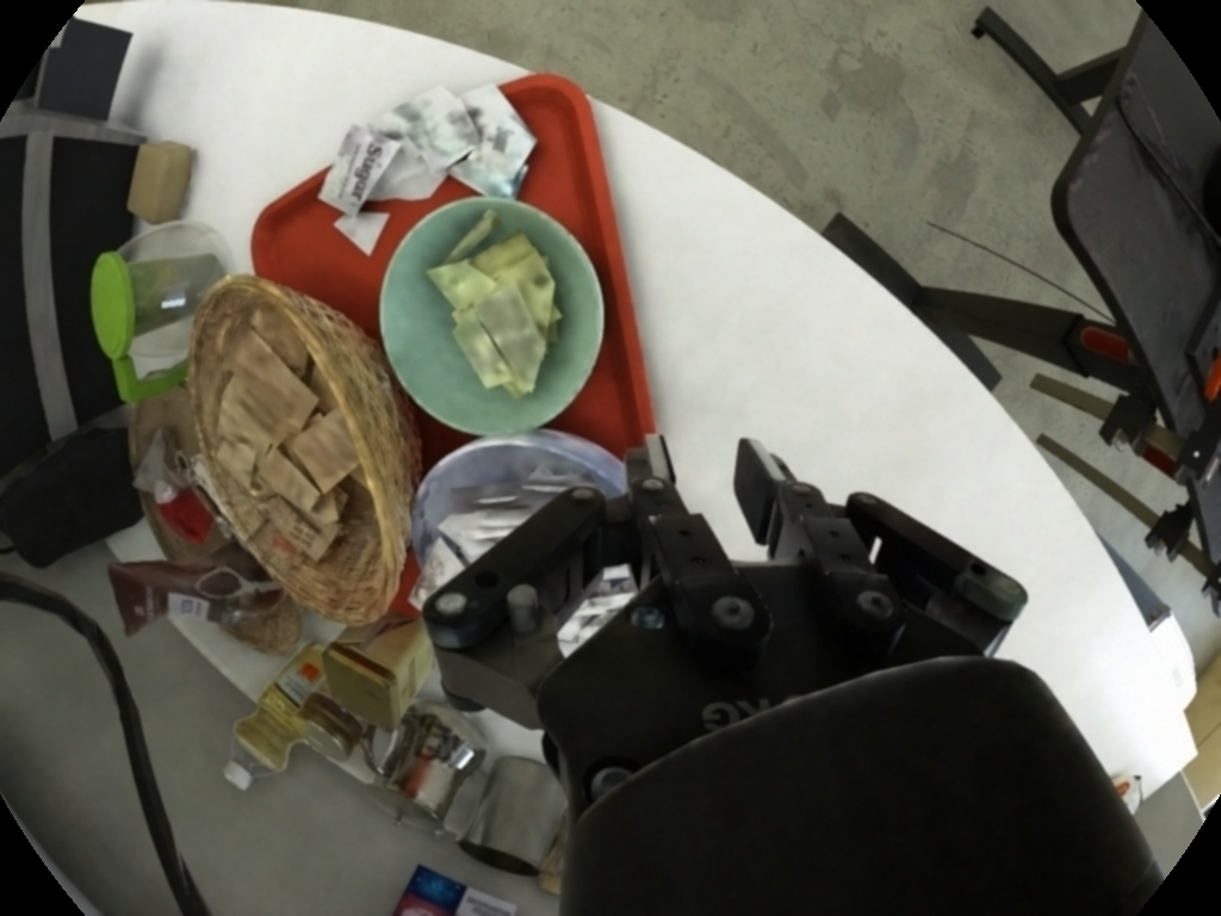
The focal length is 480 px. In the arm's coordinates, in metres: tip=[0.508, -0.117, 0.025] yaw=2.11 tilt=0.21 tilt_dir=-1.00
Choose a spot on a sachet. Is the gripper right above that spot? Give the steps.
Sachet: at (522, 334)
Spot straight below the gripper: (701, 385)
Gap right in the image ~ -0.091 m
Gap up in the image ~ 0.031 m
Image right, in the arm's axes = (cos(yaw), sin(yaw)) = (cos(2.11), sin(2.11)) = (-0.513, 0.858)
Image up, in the arm's axes = (-sin(yaw), cos(yaw)) = (-0.858, -0.513)
Move = gap right * image right + gap up * image up = -0.091 * (-0.513, 0.858) + 0.031 * (-0.858, -0.513) = (0.020, -0.094) m
Target = tip + move = (0.508, -0.117) + (0.020, -0.094) = (0.528, -0.211) m
Length of the move = sqrt(0.020**2 + (-0.094)**2) = 0.096 m
Lined up (within 0.02 m)? 0.096 >= 0.02, so no
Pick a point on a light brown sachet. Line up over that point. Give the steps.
Light brown sachet: at (264, 364)
Spot straight below the gripper: (701, 385)
Gap right in the image ~ -0.260 m
Gap up in the image ~ 0.019 m
Image right, in the arm's axes = (cos(yaw), sin(yaw)) = (cos(2.11), sin(2.11)) = (-0.513, 0.858)
Image up, in the arm's axes = (-sin(yaw), cos(yaw)) = (-0.858, -0.513)
Move = gap right * image right + gap up * image up = -0.260 * (-0.513, 0.858) + 0.019 * (-0.858, -0.513) = (0.117, -0.233) m
Target = tip + move = (0.508, -0.117) + (0.117, -0.233) = (0.625, -0.350) m
Length of the move = sqrt(0.117**2 + (-0.233)**2) = 0.261 m
Lined up to begin with (within 0.02 m)? 0.261 >= 0.02, so no
